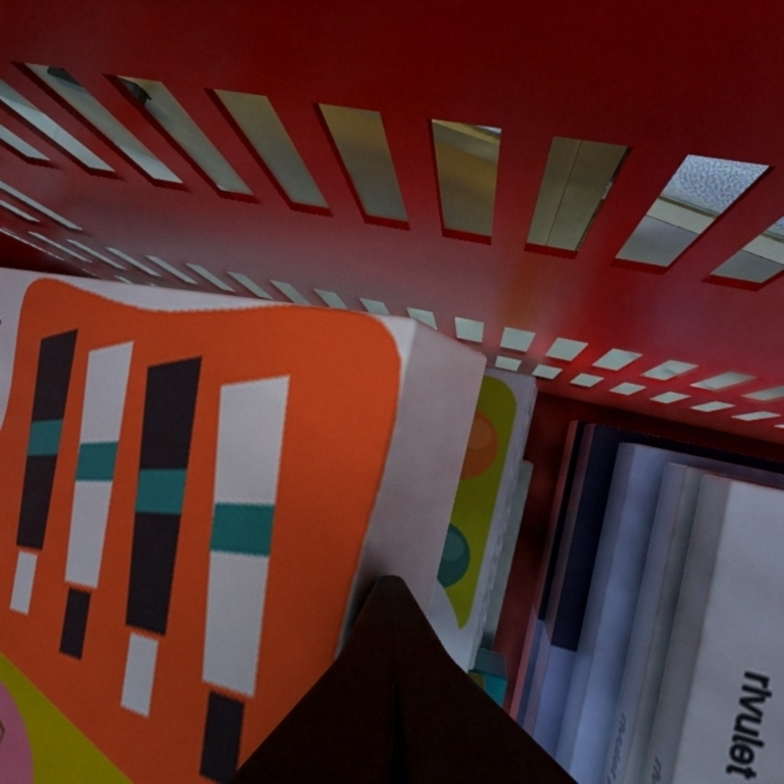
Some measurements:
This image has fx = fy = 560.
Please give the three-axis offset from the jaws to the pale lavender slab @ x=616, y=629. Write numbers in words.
right: eighty millimetres / down: sixty-nine millimetres / forward: sixty-one millimetres
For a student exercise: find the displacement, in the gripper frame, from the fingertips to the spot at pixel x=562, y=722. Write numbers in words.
right: sixty-eight millimetres / down: one hundred nineteen millimetres / forward: sixty-five millimetres
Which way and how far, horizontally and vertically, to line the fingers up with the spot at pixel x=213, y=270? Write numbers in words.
left: fifty-nine millimetres / up: forty-eight millimetres
